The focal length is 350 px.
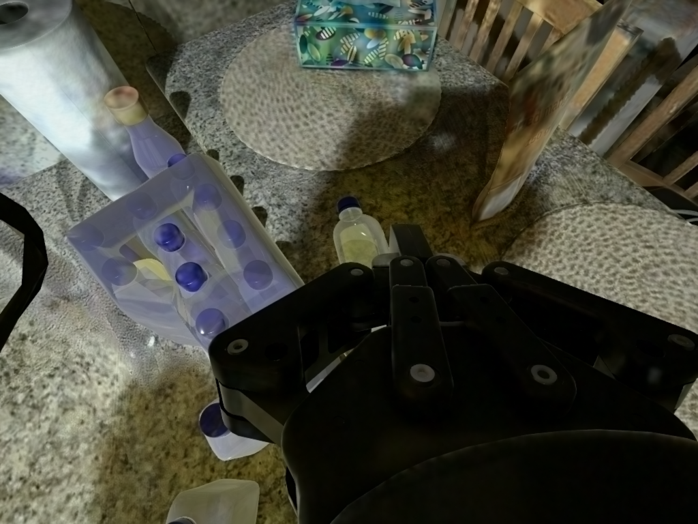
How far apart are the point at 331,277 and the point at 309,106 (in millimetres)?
542

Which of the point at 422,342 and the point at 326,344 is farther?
the point at 326,344

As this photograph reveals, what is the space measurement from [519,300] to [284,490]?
0.46m

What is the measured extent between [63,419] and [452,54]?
854 mm

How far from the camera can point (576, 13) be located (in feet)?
1.89

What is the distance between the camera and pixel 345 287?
0.363 feet

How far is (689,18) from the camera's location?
890 mm

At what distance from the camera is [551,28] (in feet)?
4.81

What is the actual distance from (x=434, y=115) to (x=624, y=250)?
334mm

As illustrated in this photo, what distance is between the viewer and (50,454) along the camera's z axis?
47.8cm

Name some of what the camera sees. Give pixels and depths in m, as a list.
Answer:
- bottle (120, 102): 0.460 m
- placemat (268, 106): 0.587 m

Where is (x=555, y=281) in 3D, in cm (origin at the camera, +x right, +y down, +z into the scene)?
(6.6, 0.6, 11.3)

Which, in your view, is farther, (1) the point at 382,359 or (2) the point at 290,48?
(2) the point at 290,48

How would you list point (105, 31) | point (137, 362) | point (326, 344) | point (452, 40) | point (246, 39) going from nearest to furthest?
point (326, 344) → point (137, 362) → point (105, 31) → point (246, 39) → point (452, 40)

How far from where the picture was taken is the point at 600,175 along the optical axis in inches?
20.73

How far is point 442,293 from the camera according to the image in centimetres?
11.2

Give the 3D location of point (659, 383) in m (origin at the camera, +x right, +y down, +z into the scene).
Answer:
(0.073, 0.028, 0.083)

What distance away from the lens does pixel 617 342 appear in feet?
0.29
